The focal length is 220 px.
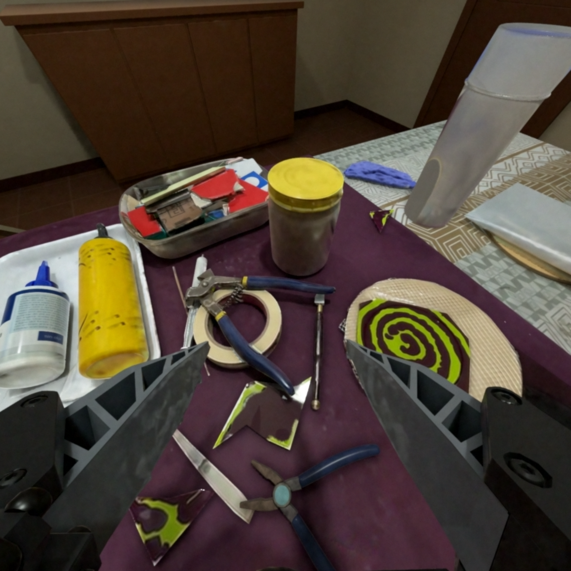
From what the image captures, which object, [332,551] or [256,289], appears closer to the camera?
[332,551]

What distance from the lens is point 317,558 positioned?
0.566 feet

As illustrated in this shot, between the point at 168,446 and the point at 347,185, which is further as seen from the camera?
the point at 347,185

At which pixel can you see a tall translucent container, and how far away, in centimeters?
(479, 142), 29.4 centimeters

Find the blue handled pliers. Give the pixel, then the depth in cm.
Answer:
(320, 557), 17.3 cm

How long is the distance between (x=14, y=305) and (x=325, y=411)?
367 mm

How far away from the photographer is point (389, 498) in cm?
20.2

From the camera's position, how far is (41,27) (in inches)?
41.92

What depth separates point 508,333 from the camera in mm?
294

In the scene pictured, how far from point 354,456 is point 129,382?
221 millimetres

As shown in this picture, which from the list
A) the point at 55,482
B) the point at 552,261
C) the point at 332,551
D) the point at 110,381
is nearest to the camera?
the point at 55,482

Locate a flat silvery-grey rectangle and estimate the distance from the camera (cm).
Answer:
(534, 221), 40.6 cm

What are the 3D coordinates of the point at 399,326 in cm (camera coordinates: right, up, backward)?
(14.7, -5.3, -28.3)

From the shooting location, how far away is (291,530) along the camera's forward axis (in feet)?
0.624

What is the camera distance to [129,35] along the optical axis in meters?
1.209

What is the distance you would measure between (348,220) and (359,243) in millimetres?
61

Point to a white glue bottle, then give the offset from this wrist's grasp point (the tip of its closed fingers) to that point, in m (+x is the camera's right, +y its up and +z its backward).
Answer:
[41, 309], offset (-0.276, 0.010, -0.130)

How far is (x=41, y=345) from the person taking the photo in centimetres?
23.1

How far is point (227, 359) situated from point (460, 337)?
0.284 m

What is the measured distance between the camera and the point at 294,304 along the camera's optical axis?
315 millimetres

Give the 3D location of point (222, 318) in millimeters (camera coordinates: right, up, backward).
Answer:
(-74, -39, -259)
